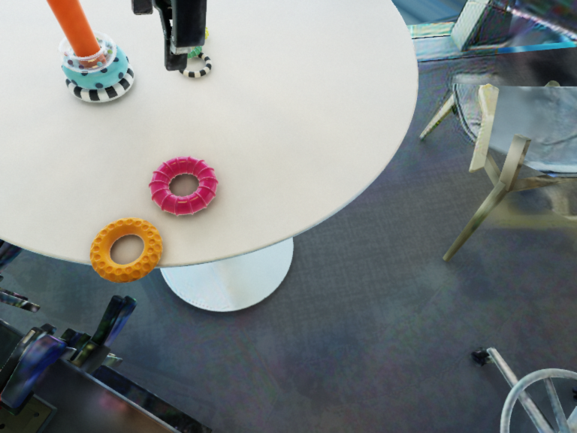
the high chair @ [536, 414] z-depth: 49 in
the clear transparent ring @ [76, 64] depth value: 21 in
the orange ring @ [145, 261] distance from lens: 18 in
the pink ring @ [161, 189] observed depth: 19 in
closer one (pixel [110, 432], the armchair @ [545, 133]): pixel [110, 432]
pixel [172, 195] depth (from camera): 19 in
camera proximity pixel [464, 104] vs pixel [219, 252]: pixel [219, 252]
